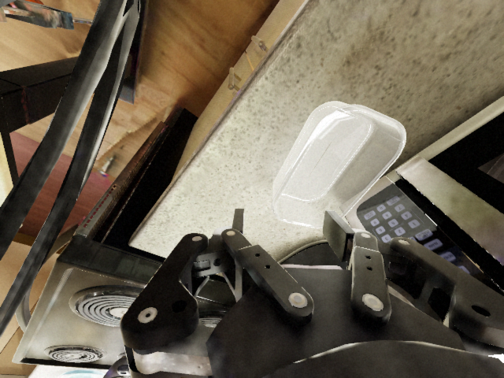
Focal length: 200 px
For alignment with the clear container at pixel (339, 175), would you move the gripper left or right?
right
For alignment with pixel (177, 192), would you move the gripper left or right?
left
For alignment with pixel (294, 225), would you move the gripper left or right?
right
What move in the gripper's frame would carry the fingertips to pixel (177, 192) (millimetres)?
left 153 mm, down 43 mm and forward 189 mm
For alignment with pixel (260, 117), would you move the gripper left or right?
left
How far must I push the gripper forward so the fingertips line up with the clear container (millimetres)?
about 192 mm
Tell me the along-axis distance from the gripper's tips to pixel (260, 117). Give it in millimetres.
about 149 mm
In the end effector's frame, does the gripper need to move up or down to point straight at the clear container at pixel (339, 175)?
down
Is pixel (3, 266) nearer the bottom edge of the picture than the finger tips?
yes
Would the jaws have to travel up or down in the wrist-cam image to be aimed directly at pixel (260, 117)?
up
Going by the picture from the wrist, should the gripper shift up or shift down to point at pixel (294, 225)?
down
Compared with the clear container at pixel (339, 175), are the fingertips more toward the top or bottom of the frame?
bottom
